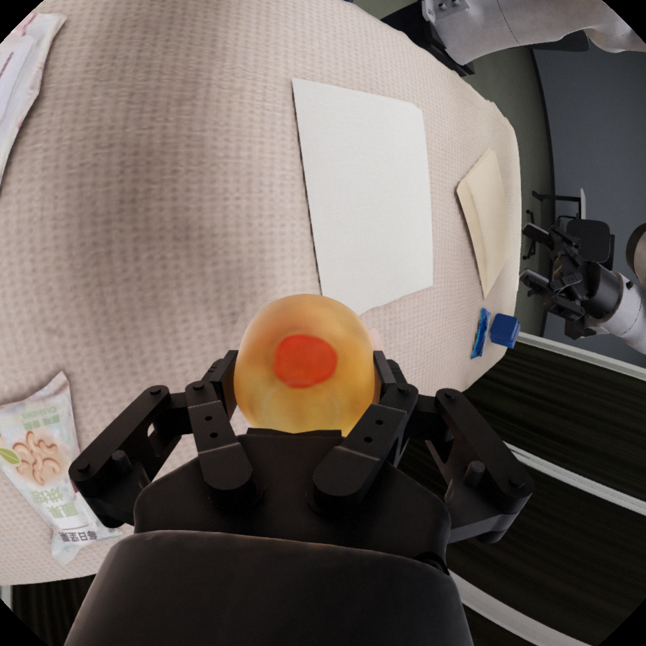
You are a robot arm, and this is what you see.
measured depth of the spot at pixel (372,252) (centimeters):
34.9
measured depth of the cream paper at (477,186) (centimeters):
48.8
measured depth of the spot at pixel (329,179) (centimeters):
28.7
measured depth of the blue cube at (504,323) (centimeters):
64.0
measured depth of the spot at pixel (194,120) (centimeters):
19.3
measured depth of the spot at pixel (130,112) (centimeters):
15.8
